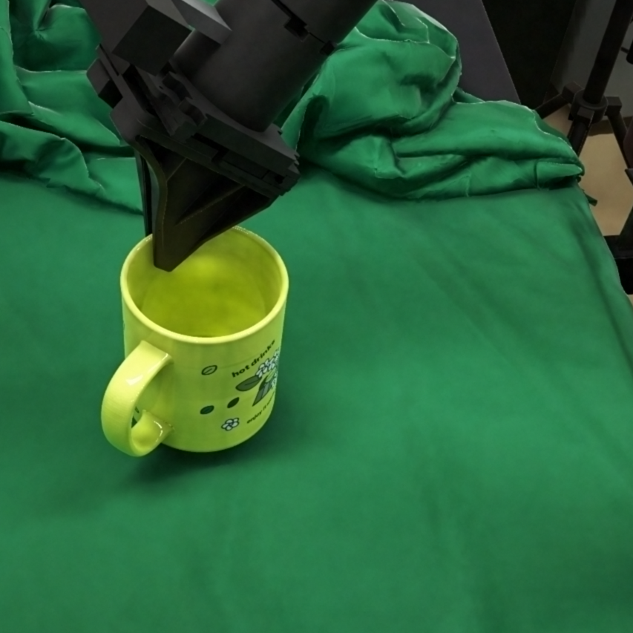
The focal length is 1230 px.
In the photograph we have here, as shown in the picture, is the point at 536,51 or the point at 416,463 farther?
the point at 536,51

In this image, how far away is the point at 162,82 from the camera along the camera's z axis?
1.838 ft

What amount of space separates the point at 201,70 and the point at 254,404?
18.5cm

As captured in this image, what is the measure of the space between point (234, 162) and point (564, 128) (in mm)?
1647

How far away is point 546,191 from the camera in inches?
34.51

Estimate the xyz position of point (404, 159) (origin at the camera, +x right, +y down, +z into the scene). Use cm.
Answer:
(6.0, -10.9, 85.0)

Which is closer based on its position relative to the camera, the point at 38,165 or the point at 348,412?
the point at 348,412

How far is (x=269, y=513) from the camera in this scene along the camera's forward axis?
26.18 inches

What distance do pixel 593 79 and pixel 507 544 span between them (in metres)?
0.94

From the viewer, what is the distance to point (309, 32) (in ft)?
1.84

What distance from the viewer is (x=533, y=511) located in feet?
2.26

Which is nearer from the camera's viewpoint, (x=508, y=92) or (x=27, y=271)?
(x=27, y=271)

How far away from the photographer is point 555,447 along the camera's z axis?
2.358 feet

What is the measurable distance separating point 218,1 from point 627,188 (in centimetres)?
159.1

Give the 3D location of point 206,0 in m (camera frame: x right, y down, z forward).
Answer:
(-0.080, -0.229, 0.893)

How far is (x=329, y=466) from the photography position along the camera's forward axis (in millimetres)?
692

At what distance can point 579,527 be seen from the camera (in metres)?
0.68
